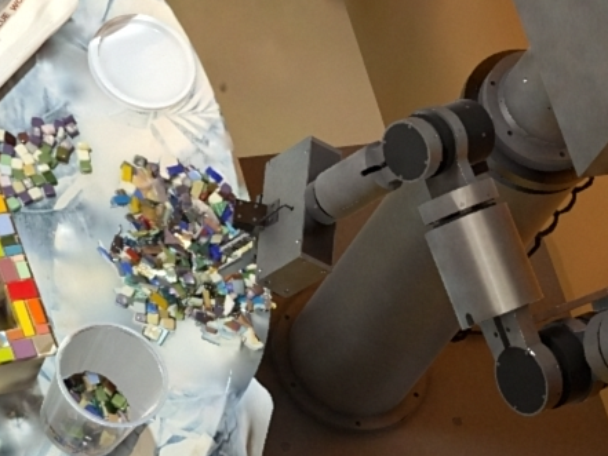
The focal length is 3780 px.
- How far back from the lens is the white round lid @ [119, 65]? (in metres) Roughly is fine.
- 4.1 metres
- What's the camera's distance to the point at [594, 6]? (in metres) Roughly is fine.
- 3.7 metres
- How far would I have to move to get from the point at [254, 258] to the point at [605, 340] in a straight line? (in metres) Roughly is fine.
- 0.4 metres
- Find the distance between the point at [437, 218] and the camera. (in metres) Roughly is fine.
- 3.7 metres
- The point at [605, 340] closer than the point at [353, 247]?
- yes
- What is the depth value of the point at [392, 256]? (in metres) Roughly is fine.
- 4.2 metres
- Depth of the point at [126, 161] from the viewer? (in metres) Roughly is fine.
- 4.0 metres
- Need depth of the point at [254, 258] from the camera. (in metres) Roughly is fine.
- 3.8 metres
